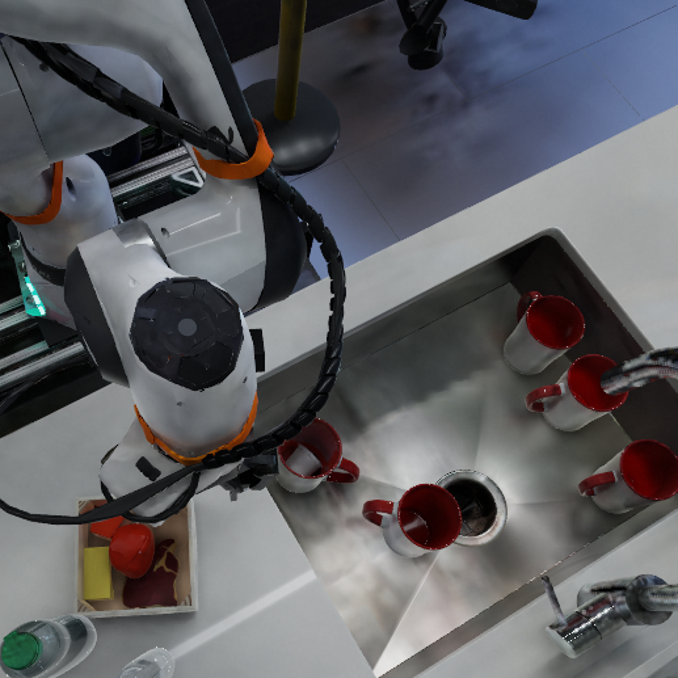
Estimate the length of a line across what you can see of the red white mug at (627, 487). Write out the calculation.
True size: about 12.8 cm
Edge pixels: (602, 507), (673, 452)
Size in the image = sqrt((673 - 602)^2 + (507 - 452)^2) = 90 px
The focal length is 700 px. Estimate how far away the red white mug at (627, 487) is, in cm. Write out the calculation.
Depth = focal length * true size / size in the image = 700 * 12.8 / 90 = 99.6 cm
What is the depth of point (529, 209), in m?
1.02
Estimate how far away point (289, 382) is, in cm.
101.9
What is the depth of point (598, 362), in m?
1.02
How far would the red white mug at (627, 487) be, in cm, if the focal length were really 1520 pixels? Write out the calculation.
Depth = focal length * true size / size in the image = 1520 * 12.8 / 90 = 216.2 cm
